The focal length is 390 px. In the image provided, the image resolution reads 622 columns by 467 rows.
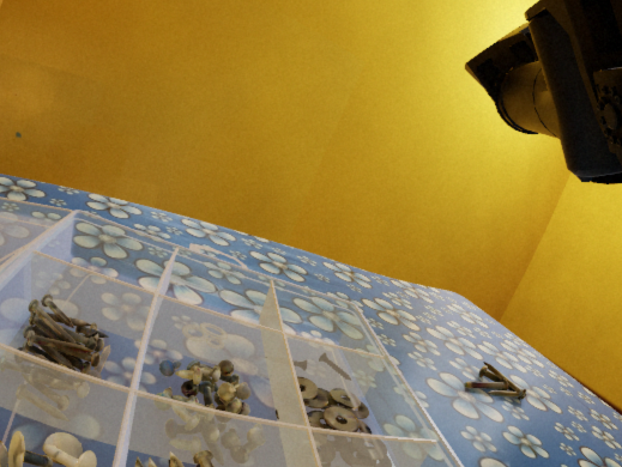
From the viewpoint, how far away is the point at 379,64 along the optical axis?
4.901ft

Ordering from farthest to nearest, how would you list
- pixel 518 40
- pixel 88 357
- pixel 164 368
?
1. pixel 518 40
2. pixel 164 368
3. pixel 88 357

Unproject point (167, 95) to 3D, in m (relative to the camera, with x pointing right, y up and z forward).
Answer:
(-0.474, 0.447, 1.171)

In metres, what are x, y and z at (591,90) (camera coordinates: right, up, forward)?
(0.139, 0.077, 0.154)

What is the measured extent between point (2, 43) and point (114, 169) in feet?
1.876

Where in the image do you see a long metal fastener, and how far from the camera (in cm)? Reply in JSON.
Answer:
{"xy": [199, 458], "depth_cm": 10.9}

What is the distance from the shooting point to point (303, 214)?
161.1cm

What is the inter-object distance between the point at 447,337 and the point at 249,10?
123.4 cm

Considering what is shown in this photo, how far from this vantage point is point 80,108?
1047mm

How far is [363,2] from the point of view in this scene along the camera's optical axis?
134.7cm

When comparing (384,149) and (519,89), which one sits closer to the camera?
(519,89)

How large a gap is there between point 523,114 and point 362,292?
23.7 centimetres

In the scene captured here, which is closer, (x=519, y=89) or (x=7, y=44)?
(x=519, y=89)

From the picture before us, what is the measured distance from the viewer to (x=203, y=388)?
15.6 centimetres

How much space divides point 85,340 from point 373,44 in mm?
1564

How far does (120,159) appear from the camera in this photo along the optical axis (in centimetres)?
117.5

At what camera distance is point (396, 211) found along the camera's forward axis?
1.857 m

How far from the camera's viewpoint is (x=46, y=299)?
0.494 feet
